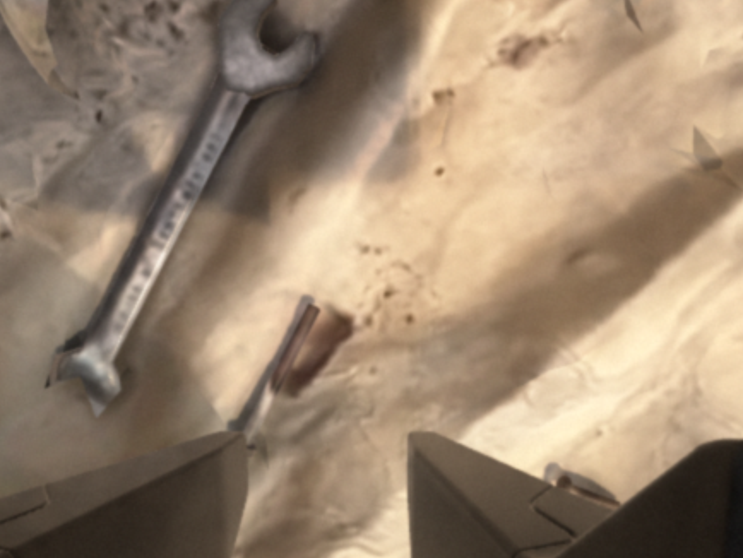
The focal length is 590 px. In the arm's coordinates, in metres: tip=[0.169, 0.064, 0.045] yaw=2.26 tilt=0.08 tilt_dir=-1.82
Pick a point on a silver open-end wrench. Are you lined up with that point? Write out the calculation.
Silver open-end wrench: at (213, 125)
Where the gripper would land: (363, 375)
Gap right in the picture ≈ -0.041 m
Gap up in the picture ≈ 0.069 m
Picture right, in the arm's axes = (cos(yaw), sin(yaw)) = (cos(2.26), sin(2.26)) = (-0.636, 0.772)
Picture up, in the arm's axes = (-sin(yaw), cos(yaw)) = (-0.772, -0.636)
Move = gap right × picture right + gap up × picture up = -0.041 × (-0.636, 0.772) + 0.069 × (-0.772, -0.636) = (-0.027, -0.076) m
New position = tip + move = (0.169, 0.064) + (-0.027, -0.076) = (0.142, -0.012) m
Length of the move = √((-0.027)² + (-0.076)²) = 0.081 m
Lined up (within 0.02 m)? 0.081 ≥ 0.02, so no
